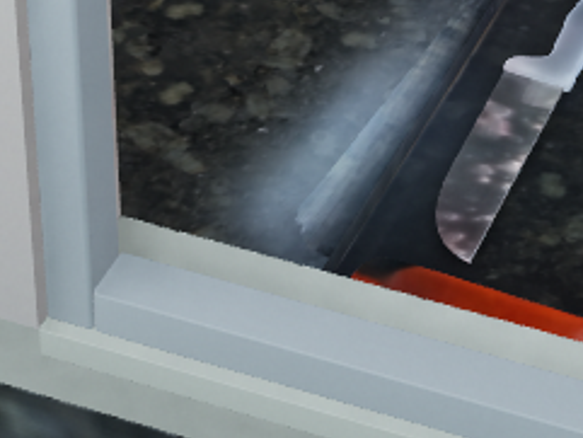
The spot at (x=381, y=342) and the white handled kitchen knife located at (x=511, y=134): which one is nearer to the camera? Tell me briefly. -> Should be the spot at (x=381, y=342).
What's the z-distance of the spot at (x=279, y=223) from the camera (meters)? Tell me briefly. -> 2.19 metres.
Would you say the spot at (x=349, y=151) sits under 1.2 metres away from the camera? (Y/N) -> N
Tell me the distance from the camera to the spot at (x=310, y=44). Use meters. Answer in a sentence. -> The spot at (x=310, y=44) sits about 2.35 metres away.
